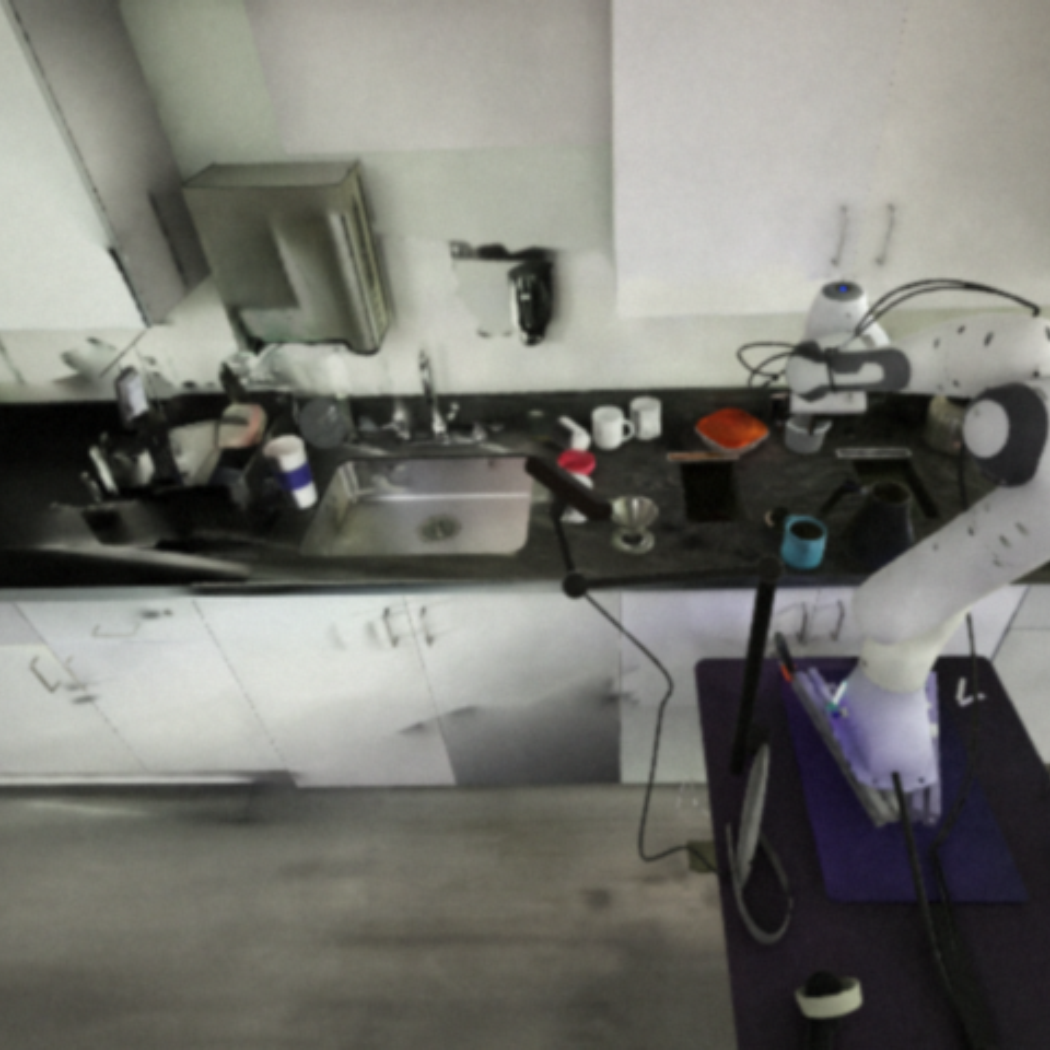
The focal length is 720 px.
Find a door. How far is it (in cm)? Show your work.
Position in the image: (534, 663)
Opposite edges: (431, 690), (618, 687)
Apparent span = sqrt((618 - 431)**2 + (690 - 687)**2) = 187 px
Physical span ~ 47.2 cm
Depth = focal length * physical span / apparent span = 720 * 47.2 / 187 = 181.7 cm
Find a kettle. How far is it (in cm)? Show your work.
Position in the image: (882, 543)
Opposite edges: (867, 485), (867, 566)
Apparent span = 566 - 485 = 81 px
Physical span ~ 17.0 cm
Depth = focal length * physical span / apparent span = 720 * 17.0 / 81 = 151.1 cm
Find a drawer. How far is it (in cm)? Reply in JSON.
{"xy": [1040, 609], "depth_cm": 159.3}
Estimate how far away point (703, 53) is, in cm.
115.8
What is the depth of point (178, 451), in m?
1.553
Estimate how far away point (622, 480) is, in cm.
178.9
